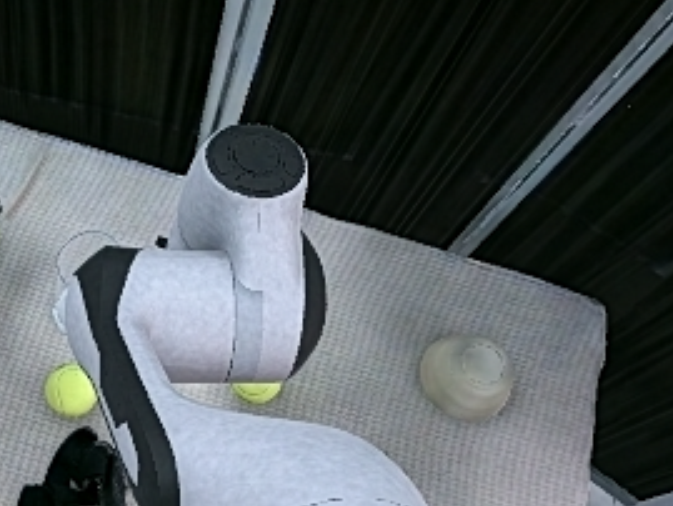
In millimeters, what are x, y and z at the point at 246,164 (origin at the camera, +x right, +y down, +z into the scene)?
(-62, -60, 627)

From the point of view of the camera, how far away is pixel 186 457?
1.504 feet

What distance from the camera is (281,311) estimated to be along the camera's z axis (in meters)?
0.62

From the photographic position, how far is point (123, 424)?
503 millimetres

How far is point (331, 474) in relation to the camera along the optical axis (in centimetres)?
43.0

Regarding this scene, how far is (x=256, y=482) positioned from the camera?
0.43 meters

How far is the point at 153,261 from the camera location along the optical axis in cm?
61.6

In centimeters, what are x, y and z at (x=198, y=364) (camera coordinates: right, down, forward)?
(-9.3, 7.6, 61.5)

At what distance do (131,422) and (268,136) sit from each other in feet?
0.80

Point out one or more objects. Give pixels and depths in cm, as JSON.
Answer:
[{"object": "black strap", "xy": [101, 464], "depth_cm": 102.9}]

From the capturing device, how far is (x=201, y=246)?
26.48 inches

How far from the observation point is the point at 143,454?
471 mm
